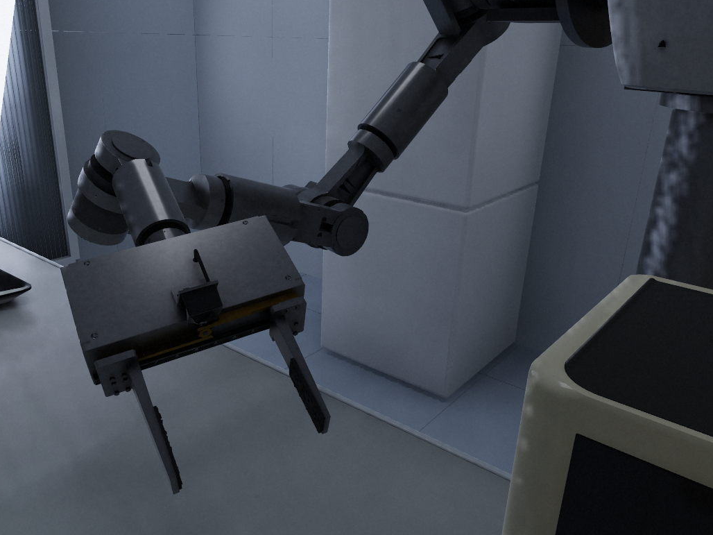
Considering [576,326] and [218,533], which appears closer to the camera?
[576,326]

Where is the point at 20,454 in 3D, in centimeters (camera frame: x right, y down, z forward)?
(-35.0, 19.4, 61.6)

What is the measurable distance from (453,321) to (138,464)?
5.263 feet

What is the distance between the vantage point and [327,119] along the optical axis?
221.6 cm

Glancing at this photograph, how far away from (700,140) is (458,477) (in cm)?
41.2

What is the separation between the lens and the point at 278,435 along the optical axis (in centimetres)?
67.1

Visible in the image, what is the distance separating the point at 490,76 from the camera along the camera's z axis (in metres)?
1.867

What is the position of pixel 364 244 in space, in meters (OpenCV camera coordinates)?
(0.028, -0.085, 2.263)

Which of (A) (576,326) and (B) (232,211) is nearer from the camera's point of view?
(A) (576,326)

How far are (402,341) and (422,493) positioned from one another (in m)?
1.679

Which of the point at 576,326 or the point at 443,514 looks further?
the point at 443,514

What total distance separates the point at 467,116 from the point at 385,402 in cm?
103.8

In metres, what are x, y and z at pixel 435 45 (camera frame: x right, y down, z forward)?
(0.116, -0.326, 0.903)

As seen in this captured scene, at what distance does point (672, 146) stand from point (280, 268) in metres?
0.447

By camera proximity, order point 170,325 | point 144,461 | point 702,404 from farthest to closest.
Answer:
point 144,461, point 170,325, point 702,404

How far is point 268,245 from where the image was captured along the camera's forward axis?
0.486 meters

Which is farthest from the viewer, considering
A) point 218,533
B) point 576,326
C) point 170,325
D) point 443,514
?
point 443,514

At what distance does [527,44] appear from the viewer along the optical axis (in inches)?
79.78

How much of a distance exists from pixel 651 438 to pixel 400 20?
190.7cm

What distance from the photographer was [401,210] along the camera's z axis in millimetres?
2125

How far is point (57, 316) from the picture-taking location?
3.013ft

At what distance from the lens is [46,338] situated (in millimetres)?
852

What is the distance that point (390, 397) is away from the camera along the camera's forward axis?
2.257 m
